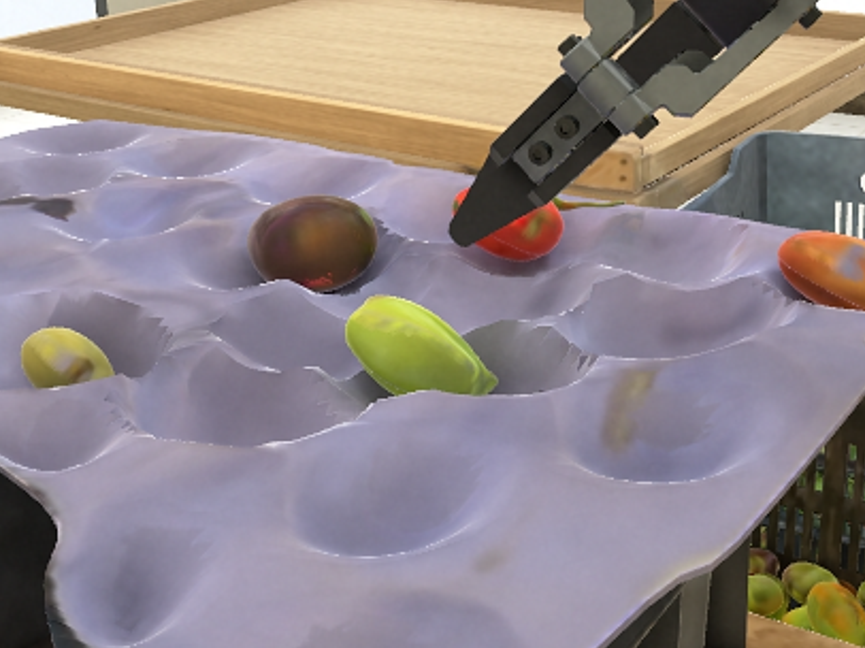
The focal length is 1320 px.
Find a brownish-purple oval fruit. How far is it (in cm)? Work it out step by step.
Location: (292, 237)
Opposite edges: (247, 244), (377, 244)
Apparent size = 377 - 247 = 130 px
True size ~ 4.9 cm
Distance from the camera = focal length * true size / apparent size = 1320 * 4.9 / 130 = 49.8 cm
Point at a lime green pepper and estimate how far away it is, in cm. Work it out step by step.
Location: (437, 359)
Opposite edges: (385, 387), (449, 324)
Apparent size = sqrt((449 - 385)**2 + (387 - 324)**2) = 90 px
True size ~ 2.9 cm
Distance from the camera = focal length * true size / apparent size = 1320 * 2.9 / 90 = 42.5 cm
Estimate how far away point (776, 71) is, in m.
2.010
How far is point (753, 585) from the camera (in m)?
1.040
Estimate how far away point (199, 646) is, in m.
0.269
